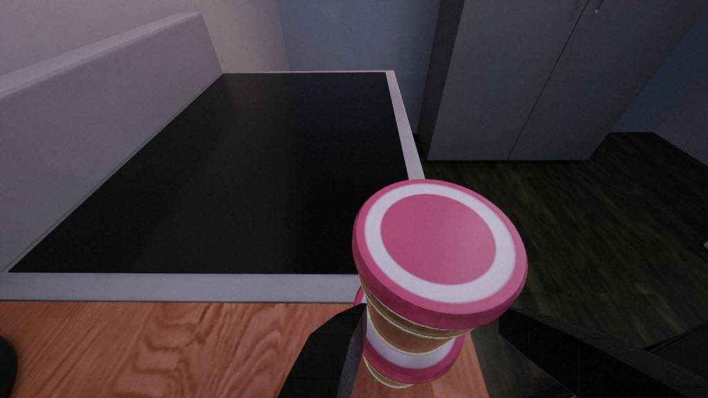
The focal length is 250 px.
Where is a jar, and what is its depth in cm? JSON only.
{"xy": [455, 245], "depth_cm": 11.7}
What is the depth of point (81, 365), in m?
0.244
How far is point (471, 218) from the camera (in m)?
0.128
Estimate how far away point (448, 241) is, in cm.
11.8
